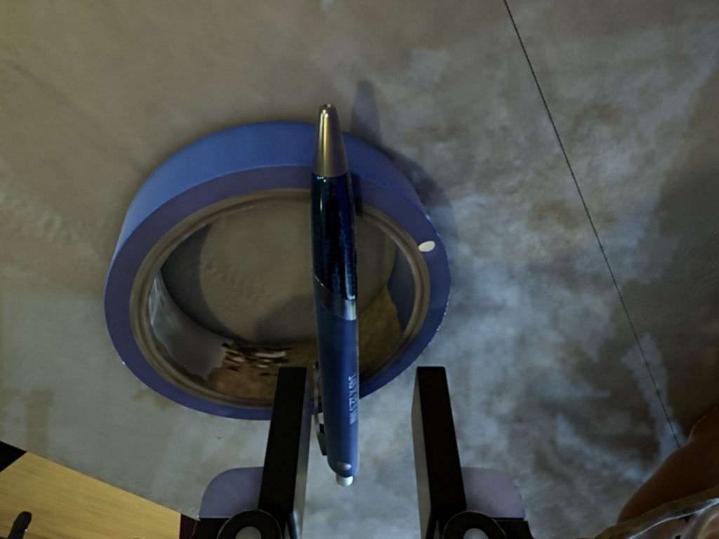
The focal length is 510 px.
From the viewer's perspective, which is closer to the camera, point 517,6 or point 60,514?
point 517,6

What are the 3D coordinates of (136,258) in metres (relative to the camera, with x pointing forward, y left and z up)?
(0.123, 0.053, 0.003)

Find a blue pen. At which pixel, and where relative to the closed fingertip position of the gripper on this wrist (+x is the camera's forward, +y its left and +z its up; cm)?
[337, 274], offset (-1.2, 0.6, 3.1)

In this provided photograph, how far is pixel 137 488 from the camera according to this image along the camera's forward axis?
226 millimetres

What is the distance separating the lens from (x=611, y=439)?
281 mm

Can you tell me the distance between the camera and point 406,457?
0.25 m

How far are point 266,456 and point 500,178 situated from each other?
106 mm

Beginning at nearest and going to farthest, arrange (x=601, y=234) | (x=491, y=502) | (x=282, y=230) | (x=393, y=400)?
(x=491, y=502) < (x=282, y=230) < (x=601, y=234) < (x=393, y=400)

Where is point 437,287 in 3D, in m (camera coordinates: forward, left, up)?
(0.148, -0.023, -0.005)

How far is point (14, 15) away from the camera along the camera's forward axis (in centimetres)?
10.9

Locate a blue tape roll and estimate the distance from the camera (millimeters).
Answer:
(261,151), 120 millimeters

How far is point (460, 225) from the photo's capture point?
0.17 m

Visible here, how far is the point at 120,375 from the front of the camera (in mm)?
181

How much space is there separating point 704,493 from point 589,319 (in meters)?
0.10

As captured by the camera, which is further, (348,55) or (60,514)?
(60,514)

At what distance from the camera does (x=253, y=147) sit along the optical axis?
122 mm

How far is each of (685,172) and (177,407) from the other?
201 mm

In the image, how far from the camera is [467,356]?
8.32 inches

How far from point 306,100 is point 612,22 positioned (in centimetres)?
8.3
